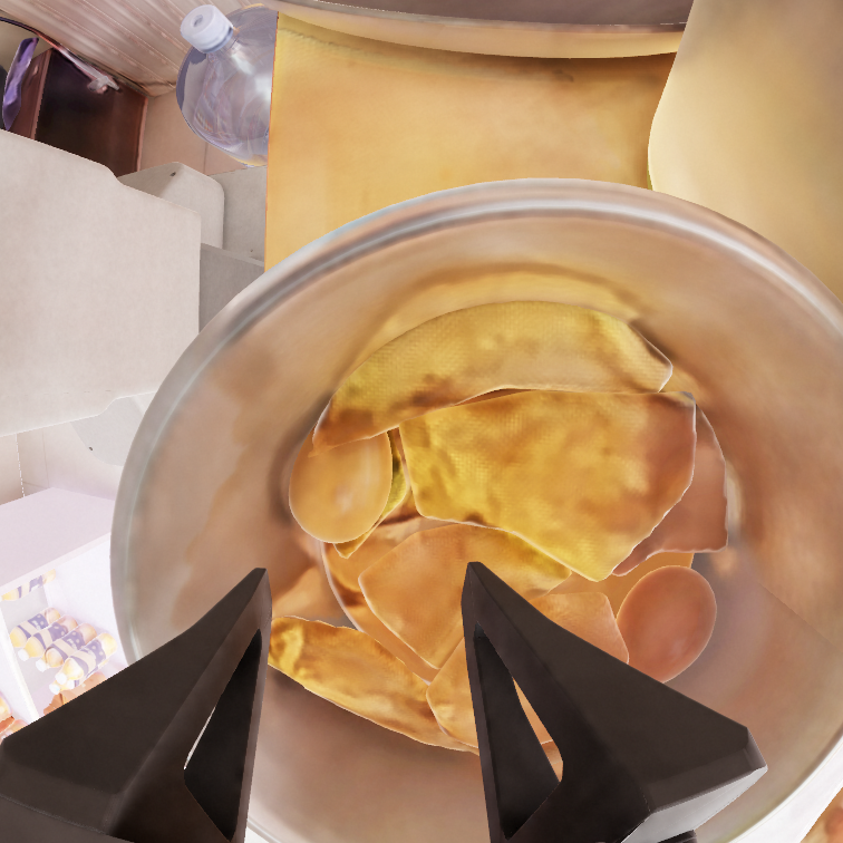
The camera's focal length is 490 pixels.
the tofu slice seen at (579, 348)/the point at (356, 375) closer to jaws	point at (356, 375)
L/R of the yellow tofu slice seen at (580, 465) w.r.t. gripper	right
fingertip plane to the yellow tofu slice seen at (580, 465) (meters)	0.03
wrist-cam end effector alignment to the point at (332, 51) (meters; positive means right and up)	(-0.01, 0.15)
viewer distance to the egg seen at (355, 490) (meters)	0.16
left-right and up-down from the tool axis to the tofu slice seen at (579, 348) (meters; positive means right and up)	(0.06, 0.05)
